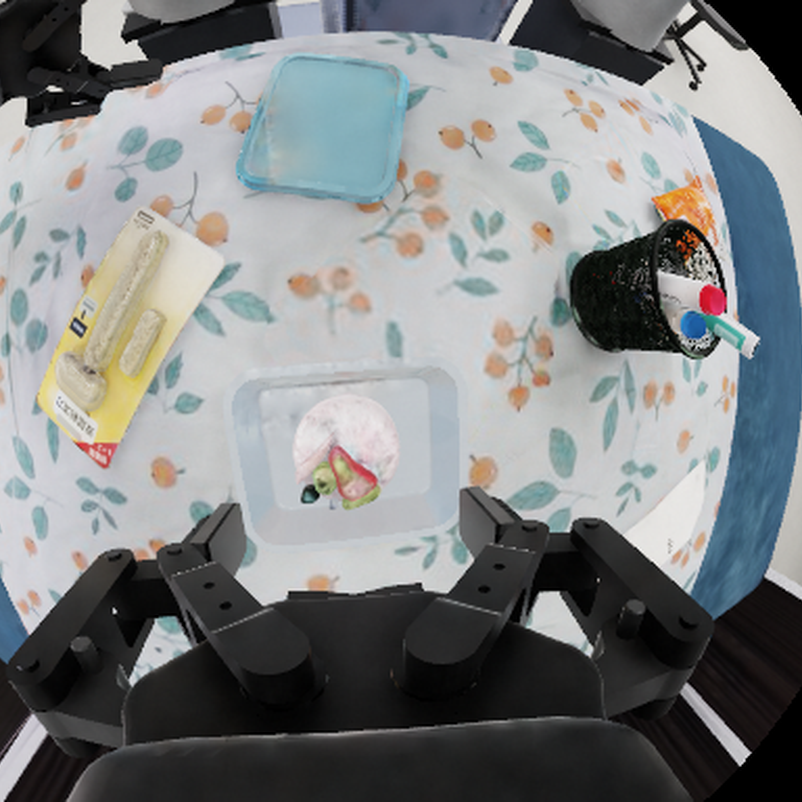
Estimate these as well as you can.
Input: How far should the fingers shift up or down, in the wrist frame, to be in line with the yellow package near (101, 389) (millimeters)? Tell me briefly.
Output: Should be 43 mm up.
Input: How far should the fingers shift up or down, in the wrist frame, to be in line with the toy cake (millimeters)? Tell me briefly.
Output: Should be 4 mm up.
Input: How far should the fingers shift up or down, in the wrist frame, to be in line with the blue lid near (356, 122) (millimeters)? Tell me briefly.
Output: Should be 244 mm up.
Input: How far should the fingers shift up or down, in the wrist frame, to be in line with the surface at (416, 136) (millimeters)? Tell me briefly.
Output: Should be 235 mm up.
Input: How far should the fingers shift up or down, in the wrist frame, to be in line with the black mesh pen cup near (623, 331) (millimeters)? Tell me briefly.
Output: Should be 86 mm up.
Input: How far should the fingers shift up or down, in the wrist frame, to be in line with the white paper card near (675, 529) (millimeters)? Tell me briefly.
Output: Should be 110 mm down.
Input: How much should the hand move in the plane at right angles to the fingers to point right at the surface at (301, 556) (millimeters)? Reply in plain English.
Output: 35 mm to the left and 89 mm down to line up with the surface at (301, 556).
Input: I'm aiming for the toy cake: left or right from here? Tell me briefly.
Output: Going by the photo, left.
